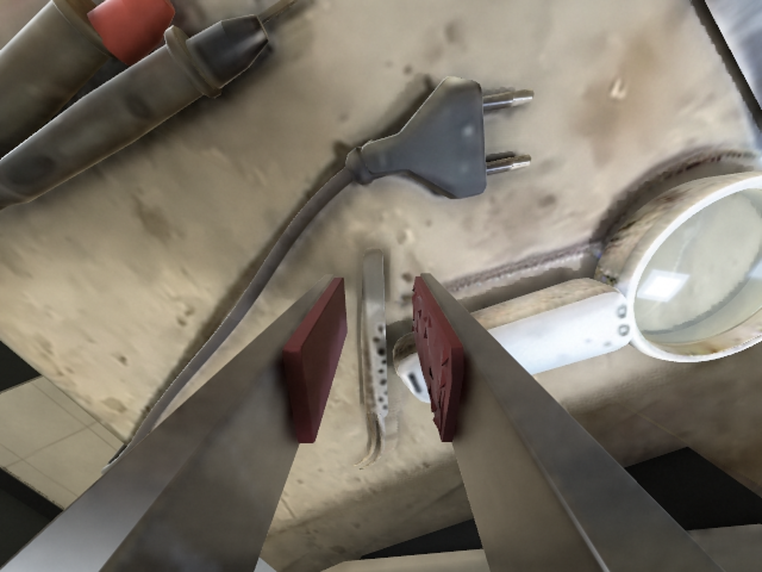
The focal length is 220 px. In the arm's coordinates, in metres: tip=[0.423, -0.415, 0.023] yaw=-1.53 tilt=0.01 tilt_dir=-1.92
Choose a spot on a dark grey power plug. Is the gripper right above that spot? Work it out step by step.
Dark grey power plug: at (456, 162)
Where the gripper would land: (378, 290)
Gap right in the image ≈ 0.026 m
Gap up in the image ≈ 0.045 m
Image right, in the arm's axes = (cos(yaw), sin(yaw)) = (cos(-1.53), sin(-1.53)) = (0.041, -0.999)
Image up, in the arm's axes = (-sin(yaw), cos(yaw)) = (0.999, 0.041)
Move = gap right × image right + gap up × image up = 0.026 × (0.041, -0.999) + 0.045 × (0.999, 0.041) = (0.046, -0.024) m
Target = tip + move = (0.423, -0.415) + (0.046, -0.024) = (0.469, -0.439) m
Length of the move = √(0.046² + (-0.024)²) = 0.052 m
Lined up (within 0.02 m)? 0.052 ≥ 0.02, so no
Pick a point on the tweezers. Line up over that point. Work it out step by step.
Tweezers: at (375, 389)
Where the gripper would land: (378, 290)
Gap right in the image ≈ -0.002 m
Gap up in the image ≈ -0.052 m
Image right, in the arm's axes = (cos(yaw), sin(yaw)) = (cos(-1.53), sin(-1.53)) = (0.041, -0.999)
Image up, in the arm's axes = (-sin(yaw), cos(yaw)) = (0.999, 0.041)
Move = gap right × image right + gap up × image up = -0.002 × (0.041, -0.999) + (-0.052) × (0.999, 0.041) = (-0.052, 0.000) m
Target = tip + move = (0.423, -0.415) + (-0.052, 0.000) = (0.371, -0.415) m
Length of the move = √((-0.052)² + 0.000²) = 0.052 m
Lined up before the move (within 0.02 m)? 0.052 ≥ 0.02, so no
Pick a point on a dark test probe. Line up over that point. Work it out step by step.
Dark test probe: at (183, 60)
Where the gripper would land: (378, 290)
Gap right in the image ≈ -0.053 m
Gap up in the image ≈ 0.072 m
Image right, in the arm's axes = (cos(yaw), sin(yaw)) = (cos(-1.53), sin(-1.53)) = (0.041, -0.999)
Image up, in the arm's axes = (-sin(yaw), cos(yaw)) = (0.999, 0.041)
Move = gap right × image right + gap up × image up = -0.053 × (0.041, -0.999) + 0.072 × (0.999, 0.041) = (0.070, 0.056) m
Target = tip + move = (0.423, -0.415) + (0.070, 0.056) = (0.493, -0.359) m
Length of the move = √(0.070² + 0.056²) = 0.090 m
Lined up before the move (within 0.02 m)? 0.090 ≥ 0.02, so no
